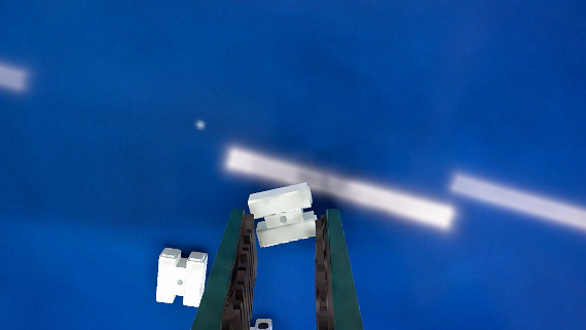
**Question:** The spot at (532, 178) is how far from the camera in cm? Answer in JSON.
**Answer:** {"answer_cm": 16}

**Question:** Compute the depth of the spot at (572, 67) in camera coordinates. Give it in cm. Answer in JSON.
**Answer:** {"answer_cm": 15}

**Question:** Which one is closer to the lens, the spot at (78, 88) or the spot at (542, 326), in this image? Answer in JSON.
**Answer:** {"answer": "spot at (78, 88)"}

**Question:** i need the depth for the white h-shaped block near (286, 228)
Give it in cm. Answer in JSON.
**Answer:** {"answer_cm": 14}

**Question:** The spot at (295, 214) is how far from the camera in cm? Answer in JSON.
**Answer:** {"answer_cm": 14}

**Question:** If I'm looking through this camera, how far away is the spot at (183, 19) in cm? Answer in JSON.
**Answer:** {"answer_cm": 15}

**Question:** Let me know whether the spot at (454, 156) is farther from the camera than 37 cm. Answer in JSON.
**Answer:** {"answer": false}

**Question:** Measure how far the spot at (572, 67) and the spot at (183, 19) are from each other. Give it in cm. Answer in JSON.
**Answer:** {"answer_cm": 14}

